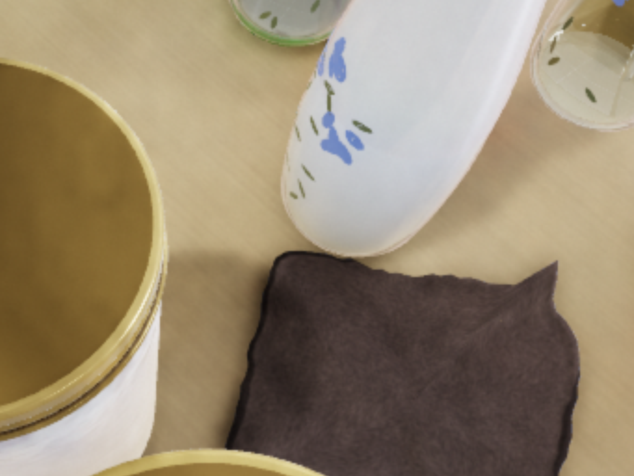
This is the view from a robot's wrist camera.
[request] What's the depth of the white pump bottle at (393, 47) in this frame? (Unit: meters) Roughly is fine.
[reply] around 0.25 m
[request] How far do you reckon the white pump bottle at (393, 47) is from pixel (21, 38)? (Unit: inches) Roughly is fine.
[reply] around 9 in
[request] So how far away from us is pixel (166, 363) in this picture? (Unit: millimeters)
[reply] around 321 mm
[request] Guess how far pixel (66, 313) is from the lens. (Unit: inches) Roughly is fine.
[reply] around 6 in
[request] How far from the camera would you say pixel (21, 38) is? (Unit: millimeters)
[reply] around 378 mm
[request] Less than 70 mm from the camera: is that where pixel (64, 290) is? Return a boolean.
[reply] false
